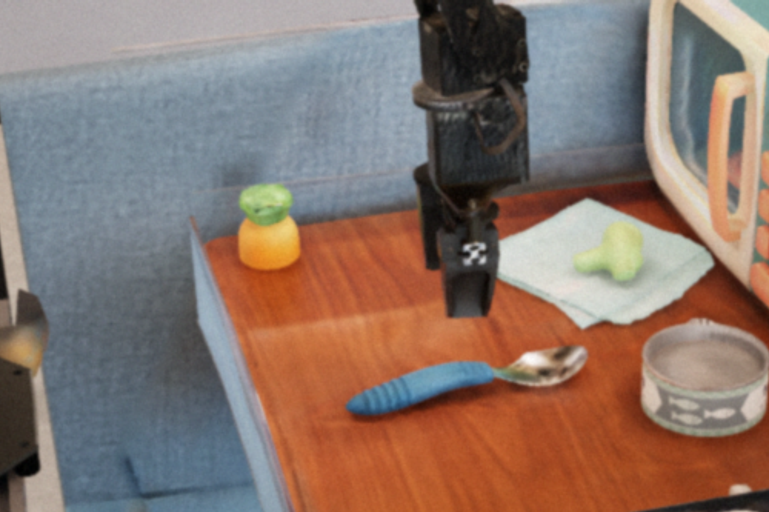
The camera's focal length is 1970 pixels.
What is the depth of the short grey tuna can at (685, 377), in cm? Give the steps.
Real size ≈ 6.5 cm
Edge pixels: (641, 377), (768, 377)
Size in pixels = 768 - 641 = 127 px
Distance from the camera = focal length × real size / size in pixels = 1970 × 6.5 / 127 = 100.8 cm
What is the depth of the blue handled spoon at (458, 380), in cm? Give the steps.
Real size ≈ 13.1 cm
Edge pixels: (350, 399), (587, 359)
Size in pixels = √((587 - 350)² + (399 - 359)²) = 240 px
Distance from the camera = focal length × real size / size in pixels = 1970 × 13.1 / 240 = 107.5 cm
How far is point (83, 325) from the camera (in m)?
1.258
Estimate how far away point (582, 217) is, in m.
1.216
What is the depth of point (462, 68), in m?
0.940
